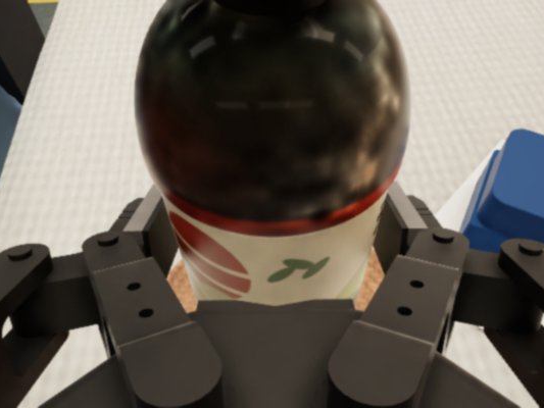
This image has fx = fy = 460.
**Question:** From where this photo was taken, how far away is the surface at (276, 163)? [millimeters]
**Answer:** 84 millimetres

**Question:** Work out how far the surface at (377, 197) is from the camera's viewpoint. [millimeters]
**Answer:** 102 millimetres

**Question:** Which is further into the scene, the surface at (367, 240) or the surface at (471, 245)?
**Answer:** the surface at (471, 245)

